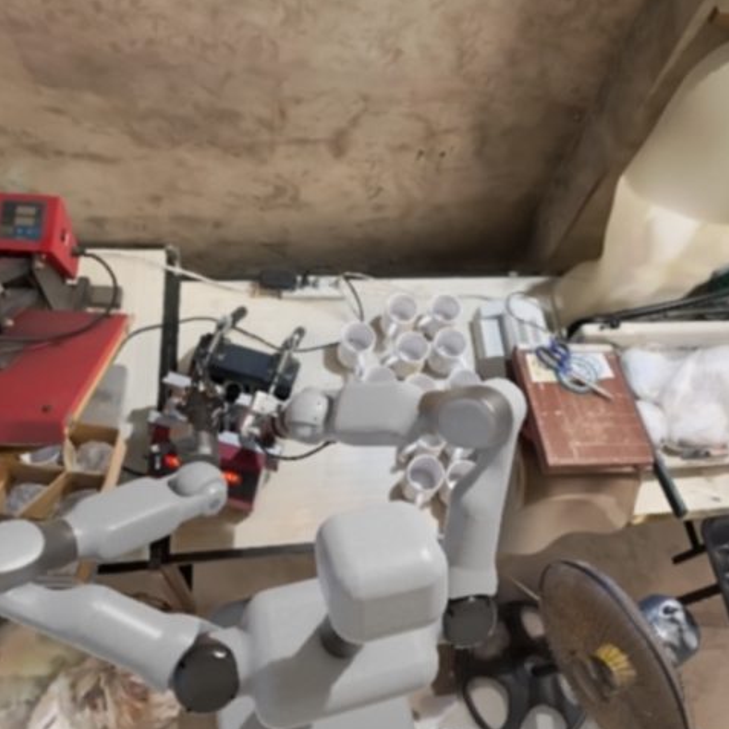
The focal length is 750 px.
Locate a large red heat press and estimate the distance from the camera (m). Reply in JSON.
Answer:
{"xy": [34, 373], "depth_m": 1.297}

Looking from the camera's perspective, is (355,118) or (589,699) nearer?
(589,699)

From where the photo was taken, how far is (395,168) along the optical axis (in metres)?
1.83

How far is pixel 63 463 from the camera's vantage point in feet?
4.90

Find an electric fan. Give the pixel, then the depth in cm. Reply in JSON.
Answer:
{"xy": [624, 657], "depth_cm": 136.2}

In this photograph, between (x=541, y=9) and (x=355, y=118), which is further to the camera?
(x=355, y=118)

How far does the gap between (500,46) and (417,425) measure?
0.84 m

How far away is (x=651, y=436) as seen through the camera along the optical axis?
5.590 feet

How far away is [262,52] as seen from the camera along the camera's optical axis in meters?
1.46

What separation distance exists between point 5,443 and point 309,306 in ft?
2.97

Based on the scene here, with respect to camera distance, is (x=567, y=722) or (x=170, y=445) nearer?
(x=170, y=445)

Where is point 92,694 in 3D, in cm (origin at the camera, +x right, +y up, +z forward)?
(-64.5, -78.2, 190.0)

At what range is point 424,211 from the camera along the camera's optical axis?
2.00 metres

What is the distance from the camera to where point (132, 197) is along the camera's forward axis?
5.993ft

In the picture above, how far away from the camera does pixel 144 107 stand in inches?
61.54

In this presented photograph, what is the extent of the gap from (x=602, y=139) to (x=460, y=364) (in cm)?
65.3

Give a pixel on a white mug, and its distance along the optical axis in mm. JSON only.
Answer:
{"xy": [422, 486], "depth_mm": 1762}

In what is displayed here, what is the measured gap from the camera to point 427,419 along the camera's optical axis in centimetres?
117.9

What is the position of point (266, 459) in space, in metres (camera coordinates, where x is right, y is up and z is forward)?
(-0.206, -0.198, 1.633)

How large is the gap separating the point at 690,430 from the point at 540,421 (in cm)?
40.5
